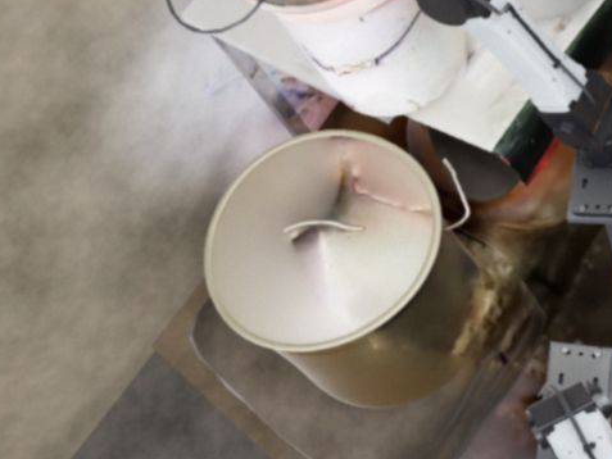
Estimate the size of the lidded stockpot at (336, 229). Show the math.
Actual span ~ 44.6 cm
Opposite edges: (216, 309), (424, 171)
Span in the image = sqrt((424 - 216)**2 + (309 - 171)**2) = 250 px
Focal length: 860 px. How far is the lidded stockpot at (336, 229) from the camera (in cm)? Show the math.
Distance = focal length * actual span / span in the image = 860 * 44.6 / 250 = 153.4 cm
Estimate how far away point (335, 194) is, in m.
1.551
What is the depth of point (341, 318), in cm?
143.9
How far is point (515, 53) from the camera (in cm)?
104.2
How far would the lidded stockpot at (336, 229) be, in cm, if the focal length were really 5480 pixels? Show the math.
Distance = focal length * actual span / span in the image = 5480 * 44.6 / 250 = 977.6 cm
